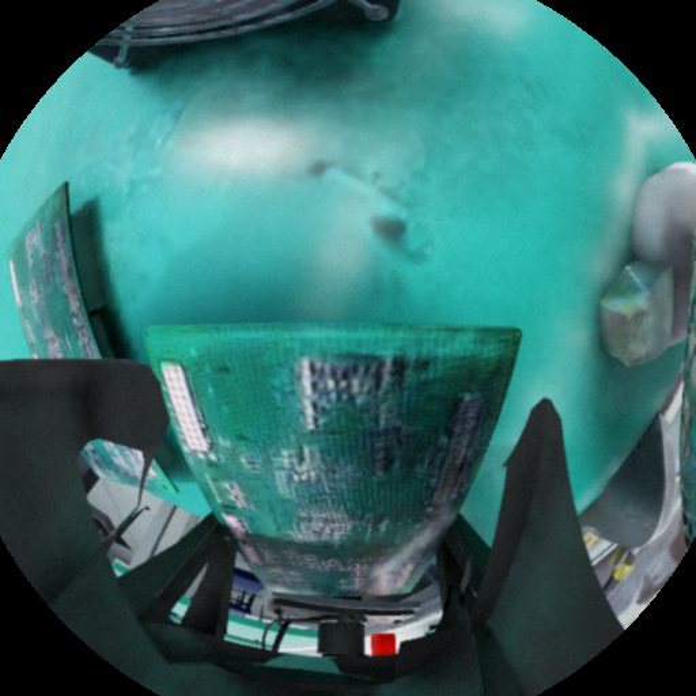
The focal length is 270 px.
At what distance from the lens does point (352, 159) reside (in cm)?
7.4

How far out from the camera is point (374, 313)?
3.73 inches

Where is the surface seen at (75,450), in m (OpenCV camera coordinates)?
(-0.020, 0.008, 0.012)

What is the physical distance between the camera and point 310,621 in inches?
8.69

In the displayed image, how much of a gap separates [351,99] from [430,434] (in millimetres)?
106

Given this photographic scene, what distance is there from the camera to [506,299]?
3.61 inches

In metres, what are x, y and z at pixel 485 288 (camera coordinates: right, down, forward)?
(0.051, -0.022, 0.090)

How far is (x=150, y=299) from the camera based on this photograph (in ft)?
0.302

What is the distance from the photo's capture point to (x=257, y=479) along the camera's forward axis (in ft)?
0.223

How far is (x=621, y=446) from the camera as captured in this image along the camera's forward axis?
0.126 metres

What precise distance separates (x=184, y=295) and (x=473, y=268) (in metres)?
0.109

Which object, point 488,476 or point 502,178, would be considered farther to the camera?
point 488,476

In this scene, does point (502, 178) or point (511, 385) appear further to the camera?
point (511, 385)

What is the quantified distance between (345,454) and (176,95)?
143 millimetres

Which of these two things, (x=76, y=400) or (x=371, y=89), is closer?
(x=76, y=400)

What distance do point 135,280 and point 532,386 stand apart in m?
0.183

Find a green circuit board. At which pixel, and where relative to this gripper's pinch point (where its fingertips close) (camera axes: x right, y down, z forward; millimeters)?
(333, 438), offset (2, -48, -37)

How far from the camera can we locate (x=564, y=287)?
88 millimetres
